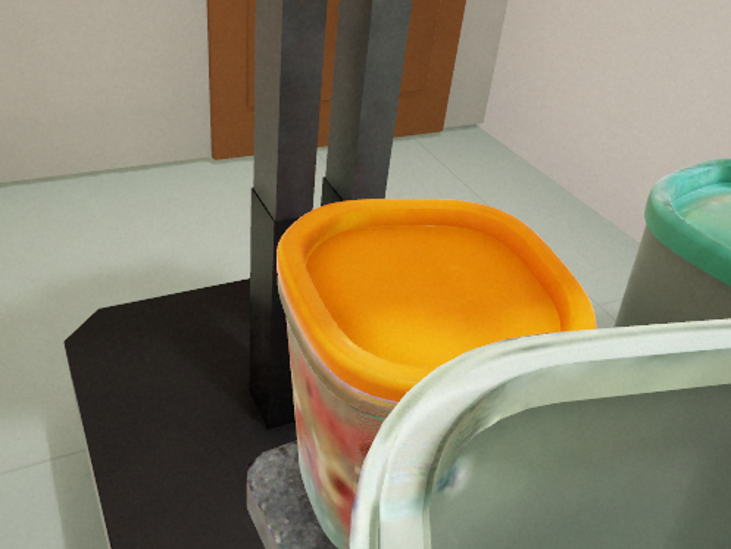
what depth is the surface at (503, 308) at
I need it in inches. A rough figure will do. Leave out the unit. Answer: 11
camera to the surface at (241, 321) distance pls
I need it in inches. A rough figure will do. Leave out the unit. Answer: 47
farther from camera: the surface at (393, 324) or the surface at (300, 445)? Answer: surface at (300, 445)
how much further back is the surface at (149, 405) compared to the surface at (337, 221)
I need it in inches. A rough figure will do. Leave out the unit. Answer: 28
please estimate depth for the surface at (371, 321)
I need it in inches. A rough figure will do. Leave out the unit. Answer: 11
